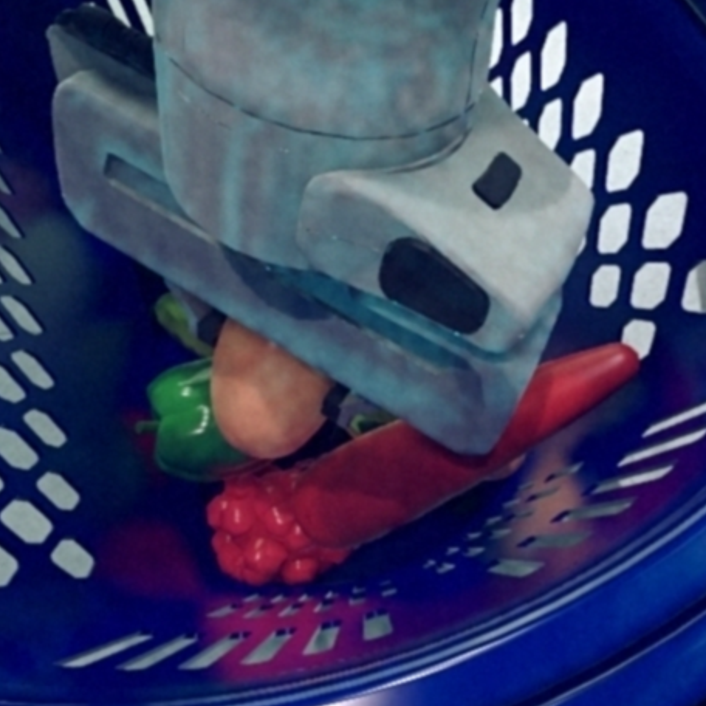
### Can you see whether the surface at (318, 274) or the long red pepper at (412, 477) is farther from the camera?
The long red pepper at (412, 477), I'd say.

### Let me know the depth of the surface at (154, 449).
38.3 cm or so.

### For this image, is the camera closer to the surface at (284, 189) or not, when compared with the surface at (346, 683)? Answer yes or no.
No.

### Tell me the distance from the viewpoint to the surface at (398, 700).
10.9 cm from the camera.

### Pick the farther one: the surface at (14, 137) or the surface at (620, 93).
The surface at (14, 137) is deeper.

